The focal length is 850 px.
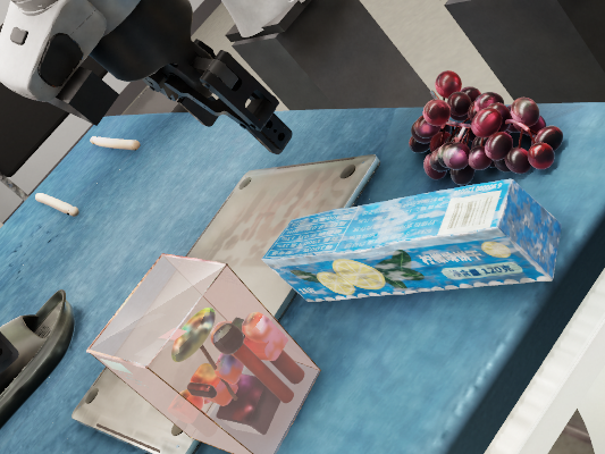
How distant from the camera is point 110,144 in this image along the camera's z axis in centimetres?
131.8

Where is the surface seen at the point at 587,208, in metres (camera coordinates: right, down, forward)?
(0.171, -0.011, 0.514)

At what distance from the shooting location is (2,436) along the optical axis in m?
0.863

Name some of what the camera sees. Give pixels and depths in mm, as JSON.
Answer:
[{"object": "transparent pinkish box", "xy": [217, 384], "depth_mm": 521}]

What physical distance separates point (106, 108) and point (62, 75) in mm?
33

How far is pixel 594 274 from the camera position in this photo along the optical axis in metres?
0.509

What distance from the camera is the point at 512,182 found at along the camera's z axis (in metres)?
0.495

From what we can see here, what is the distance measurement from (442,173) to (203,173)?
16.51 inches

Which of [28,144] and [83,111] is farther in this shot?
[28,144]

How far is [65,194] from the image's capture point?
133.8 centimetres

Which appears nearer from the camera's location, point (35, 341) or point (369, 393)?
point (369, 393)

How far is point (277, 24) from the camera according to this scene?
116.3 cm

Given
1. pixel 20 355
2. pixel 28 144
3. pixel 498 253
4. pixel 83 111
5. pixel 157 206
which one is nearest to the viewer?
pixel 498 253

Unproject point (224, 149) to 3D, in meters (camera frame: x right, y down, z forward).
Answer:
(-0.092, -0.092, 1.000)

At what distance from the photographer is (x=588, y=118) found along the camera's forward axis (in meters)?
0.574

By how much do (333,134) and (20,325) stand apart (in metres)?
0.398

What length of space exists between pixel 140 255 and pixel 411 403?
0.518 m

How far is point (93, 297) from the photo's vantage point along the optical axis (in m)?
0.957
